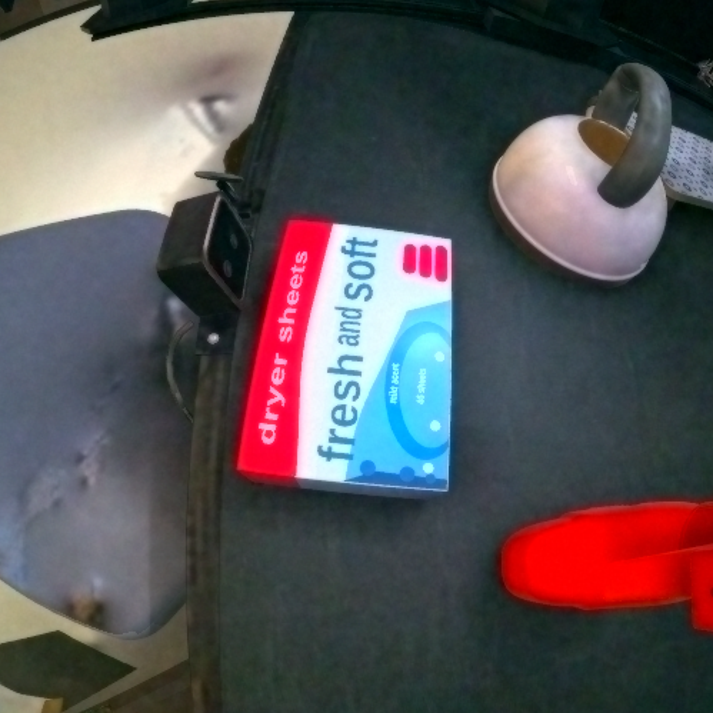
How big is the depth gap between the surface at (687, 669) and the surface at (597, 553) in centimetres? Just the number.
2.3
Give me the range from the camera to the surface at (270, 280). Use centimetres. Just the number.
22.7
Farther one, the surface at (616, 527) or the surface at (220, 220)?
surface at (220, 220)
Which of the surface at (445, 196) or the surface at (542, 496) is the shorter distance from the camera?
surface at (542, 496)
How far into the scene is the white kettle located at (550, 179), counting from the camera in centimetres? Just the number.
20.8
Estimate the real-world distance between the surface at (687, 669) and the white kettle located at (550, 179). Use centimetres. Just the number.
29.7
